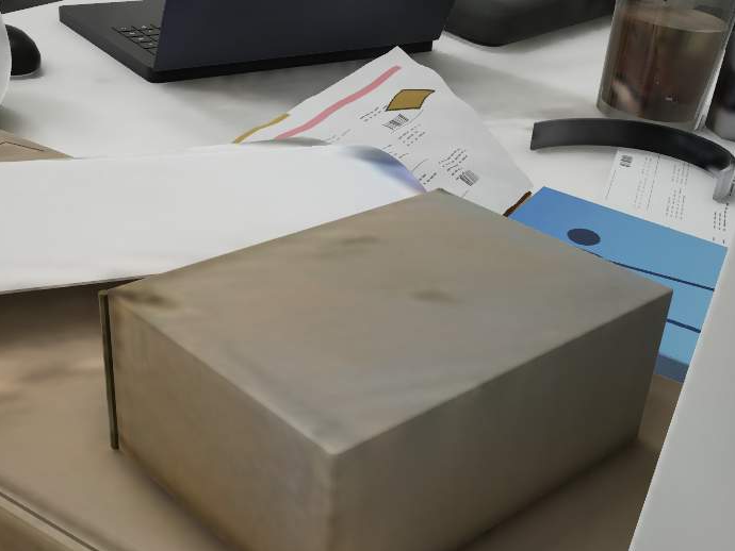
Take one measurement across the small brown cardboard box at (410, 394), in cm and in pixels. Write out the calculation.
Real span: about 15.1 cm
Endpoints: (148, 475), (666, 317)
Span in pixels = sqrt((666 - 148)^2 + (475 - 317)^2) = 542 px
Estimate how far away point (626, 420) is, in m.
0.293
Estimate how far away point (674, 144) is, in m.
0.741
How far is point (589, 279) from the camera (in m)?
0.281
